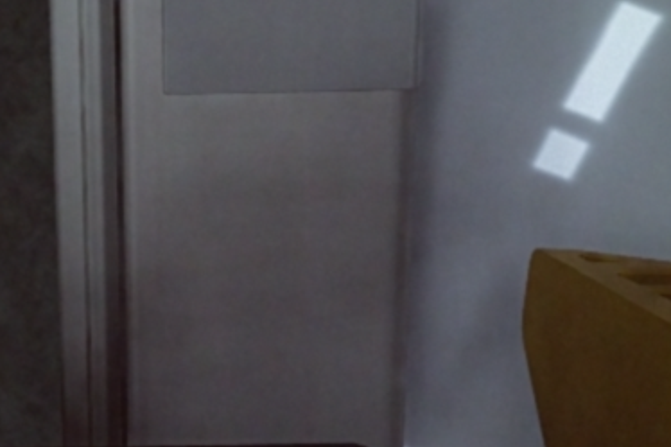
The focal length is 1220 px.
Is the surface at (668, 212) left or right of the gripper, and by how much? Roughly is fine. right by 7cm
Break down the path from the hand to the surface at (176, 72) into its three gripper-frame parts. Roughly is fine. left by 1cm, up by 3cm, forward by 1cm
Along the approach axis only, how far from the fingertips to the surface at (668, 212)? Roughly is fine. approximately 2cm
